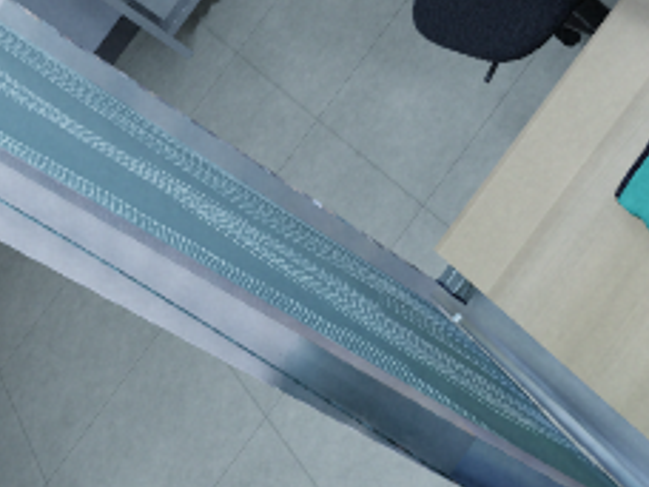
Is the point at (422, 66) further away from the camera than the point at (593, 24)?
yes
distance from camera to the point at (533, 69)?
3.0m from the camera.
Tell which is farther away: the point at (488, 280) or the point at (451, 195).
the point at (451, 195)
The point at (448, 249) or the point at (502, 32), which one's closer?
The point at (448, 249) is the nearer one.
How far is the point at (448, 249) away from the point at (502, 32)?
~0.7m
